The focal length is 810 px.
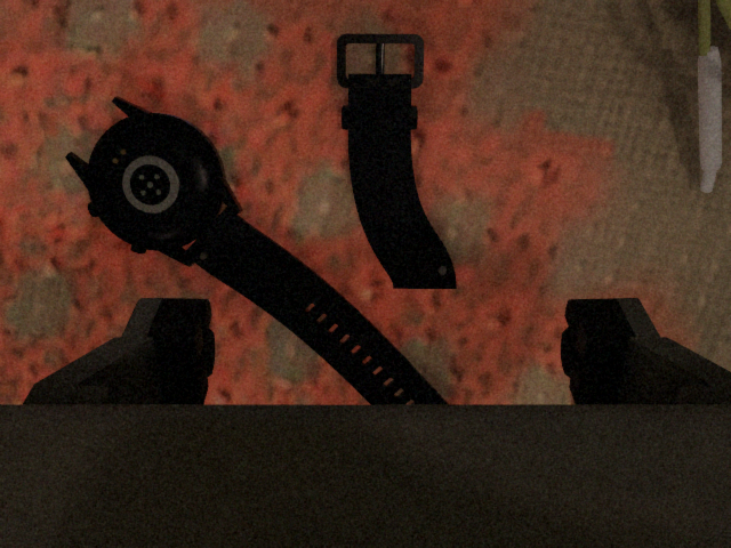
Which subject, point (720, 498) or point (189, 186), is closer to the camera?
point (720, 498)

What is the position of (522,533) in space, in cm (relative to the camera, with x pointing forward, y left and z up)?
(10.6, -2.0, -3.4)

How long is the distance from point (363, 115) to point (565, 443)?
0.17 m

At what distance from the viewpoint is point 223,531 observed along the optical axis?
0.347 feet

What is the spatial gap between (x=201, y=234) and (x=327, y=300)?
49 mm

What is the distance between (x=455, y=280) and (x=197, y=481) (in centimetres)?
17.9

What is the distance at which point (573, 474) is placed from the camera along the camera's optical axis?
0.11 metres

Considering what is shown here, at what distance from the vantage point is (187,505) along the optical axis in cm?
11.0

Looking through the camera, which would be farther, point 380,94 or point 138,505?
point 380,94

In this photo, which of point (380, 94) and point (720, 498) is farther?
point (380, 94)

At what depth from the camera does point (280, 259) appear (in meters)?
0.28

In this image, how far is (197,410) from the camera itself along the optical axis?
5.02 inches

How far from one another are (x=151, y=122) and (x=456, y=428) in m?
0.18

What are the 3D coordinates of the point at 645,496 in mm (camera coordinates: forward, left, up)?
(111, -38, -30)

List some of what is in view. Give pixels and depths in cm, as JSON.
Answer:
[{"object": "black smartwatch", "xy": [128, 187], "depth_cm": 26.7}]

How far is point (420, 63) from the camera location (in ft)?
0.86

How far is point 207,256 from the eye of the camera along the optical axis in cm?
27.4

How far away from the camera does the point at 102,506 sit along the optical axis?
0.11 m
